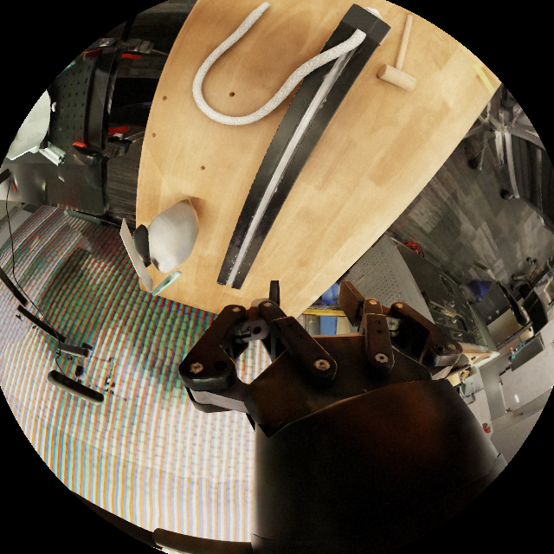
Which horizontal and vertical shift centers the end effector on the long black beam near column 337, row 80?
64 mm right; 268 mm up
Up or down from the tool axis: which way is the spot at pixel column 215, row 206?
up
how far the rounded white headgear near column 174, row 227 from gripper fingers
276 mm
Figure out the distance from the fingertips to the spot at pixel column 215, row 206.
346 mm
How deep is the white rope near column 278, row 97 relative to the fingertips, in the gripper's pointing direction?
154 mm
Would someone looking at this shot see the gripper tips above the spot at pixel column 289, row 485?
yes
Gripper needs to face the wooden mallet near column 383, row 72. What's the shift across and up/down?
152 mm right; 320 mm up
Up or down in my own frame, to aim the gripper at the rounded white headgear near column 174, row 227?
up
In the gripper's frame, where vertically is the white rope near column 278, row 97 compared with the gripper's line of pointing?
238 mm up
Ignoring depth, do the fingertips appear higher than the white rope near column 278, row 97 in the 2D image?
no
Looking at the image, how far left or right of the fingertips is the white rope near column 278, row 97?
22 mm left
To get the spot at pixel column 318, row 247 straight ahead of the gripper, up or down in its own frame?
down
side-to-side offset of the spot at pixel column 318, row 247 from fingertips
88 mm right
